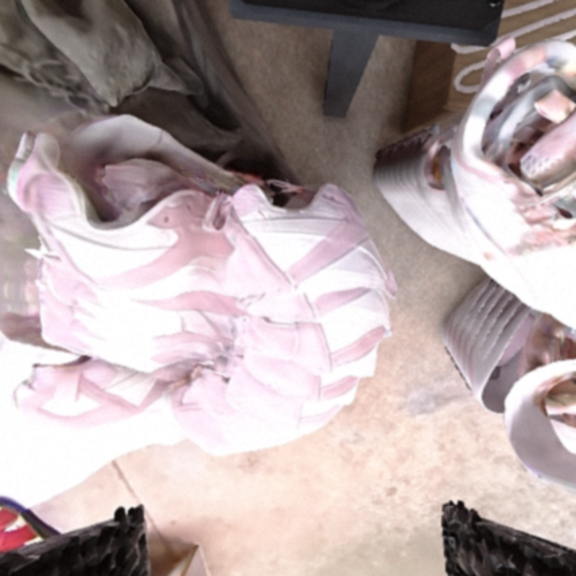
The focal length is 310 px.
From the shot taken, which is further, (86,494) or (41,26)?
(86,494)

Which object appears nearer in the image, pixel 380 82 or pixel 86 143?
pixel 86 143

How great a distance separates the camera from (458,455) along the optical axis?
0.78m

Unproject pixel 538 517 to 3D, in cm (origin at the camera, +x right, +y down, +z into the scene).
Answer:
(71.9, 65.5, 83.4)

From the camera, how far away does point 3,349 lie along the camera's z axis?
762 millimetres

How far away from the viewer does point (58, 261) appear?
0.26 m

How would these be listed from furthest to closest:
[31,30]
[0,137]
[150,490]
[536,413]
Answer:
[150,490], [536,413], [0,137], [31,30]

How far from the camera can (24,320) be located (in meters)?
0.45

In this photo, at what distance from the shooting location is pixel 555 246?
204 mm

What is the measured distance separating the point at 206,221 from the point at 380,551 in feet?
3.67

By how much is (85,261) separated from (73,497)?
1006 millimetres

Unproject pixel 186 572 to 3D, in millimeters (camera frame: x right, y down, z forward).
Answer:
(-267, 765, 864)

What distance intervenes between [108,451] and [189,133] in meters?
0.85

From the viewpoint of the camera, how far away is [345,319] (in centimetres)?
22.4

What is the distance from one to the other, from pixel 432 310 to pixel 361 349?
503mm

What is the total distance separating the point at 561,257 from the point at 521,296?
80 millimetres

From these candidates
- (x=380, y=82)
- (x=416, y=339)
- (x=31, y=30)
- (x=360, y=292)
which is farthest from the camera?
(x=416, y=339)

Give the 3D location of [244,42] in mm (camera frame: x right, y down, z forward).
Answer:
(-76, -443, 558)

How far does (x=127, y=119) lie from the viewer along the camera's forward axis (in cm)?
23.3

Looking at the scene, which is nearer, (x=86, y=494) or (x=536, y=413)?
(x=536, y=413)

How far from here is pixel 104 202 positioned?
0.21 m

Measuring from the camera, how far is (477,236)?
0.28m

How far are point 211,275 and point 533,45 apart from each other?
0.26 meters
